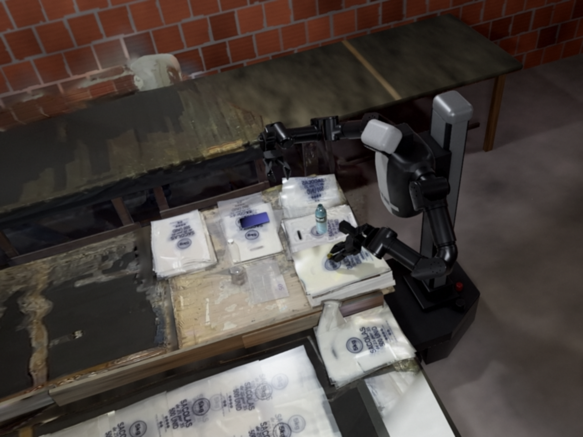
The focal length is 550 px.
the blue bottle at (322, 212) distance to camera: 2.67 m
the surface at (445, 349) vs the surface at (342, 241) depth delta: 0.50 m
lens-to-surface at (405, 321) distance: 2.93 m
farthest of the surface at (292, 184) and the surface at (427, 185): the surface at (292, 184)
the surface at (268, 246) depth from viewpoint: 2.76 m
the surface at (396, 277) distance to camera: 3.14 m
